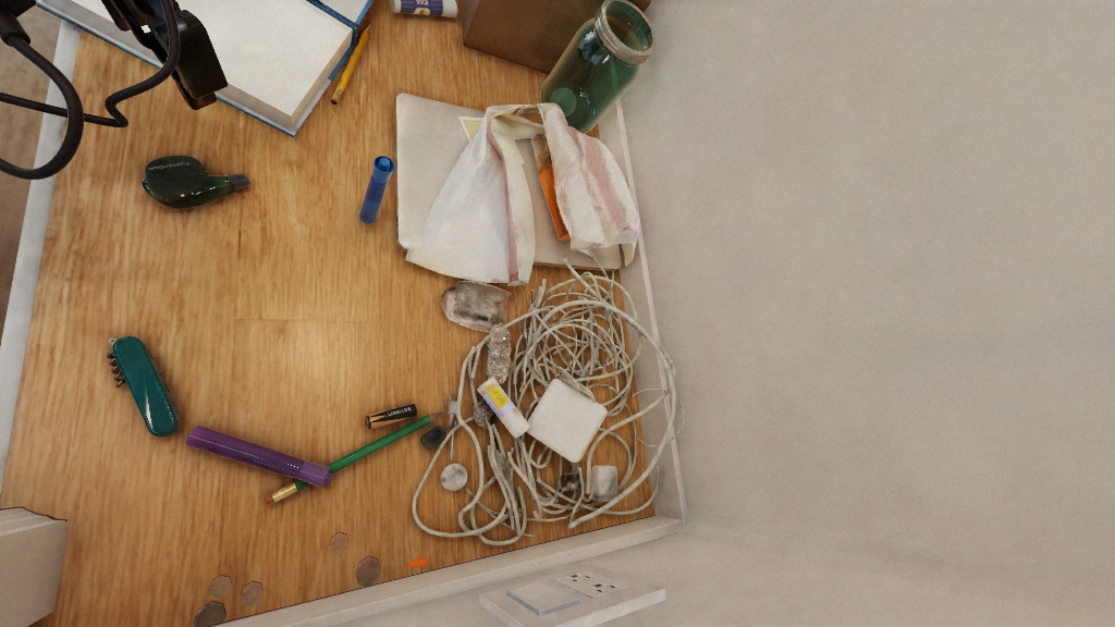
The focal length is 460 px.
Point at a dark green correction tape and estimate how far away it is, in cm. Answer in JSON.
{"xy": [174, 183], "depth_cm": 42.9}
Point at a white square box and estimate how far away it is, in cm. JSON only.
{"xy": [562, 430], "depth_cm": 51.8}
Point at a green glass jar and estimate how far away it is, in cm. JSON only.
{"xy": [579, 68], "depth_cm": 61.2}
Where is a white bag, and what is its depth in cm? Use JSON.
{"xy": [504, 255], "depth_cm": 56.1}
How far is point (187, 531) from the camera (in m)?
0.39
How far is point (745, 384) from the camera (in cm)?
49.6
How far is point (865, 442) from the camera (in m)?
0.39
